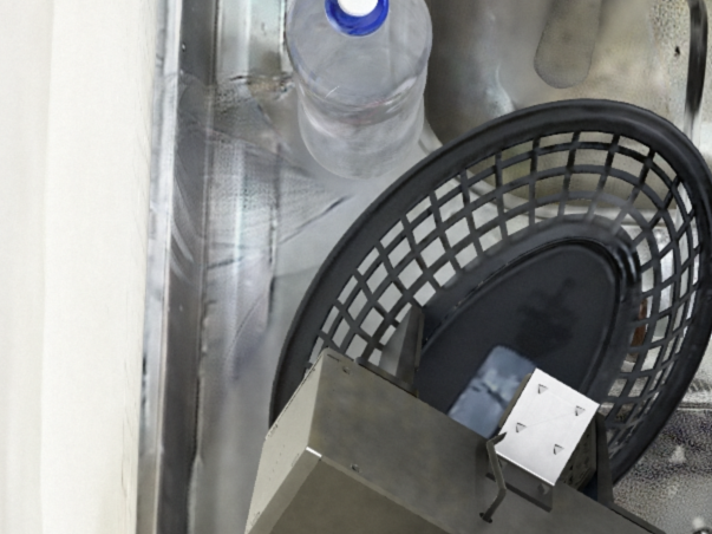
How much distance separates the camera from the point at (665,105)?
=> approximately 1.6 m
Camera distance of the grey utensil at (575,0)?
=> approximately 1.6 m
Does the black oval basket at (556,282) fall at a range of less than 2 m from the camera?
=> yes
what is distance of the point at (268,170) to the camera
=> approximately 1.4 m
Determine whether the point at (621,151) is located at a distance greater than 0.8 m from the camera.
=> yes
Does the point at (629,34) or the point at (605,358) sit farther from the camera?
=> the point at (629,34)
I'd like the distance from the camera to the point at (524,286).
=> approximately 1.2 m
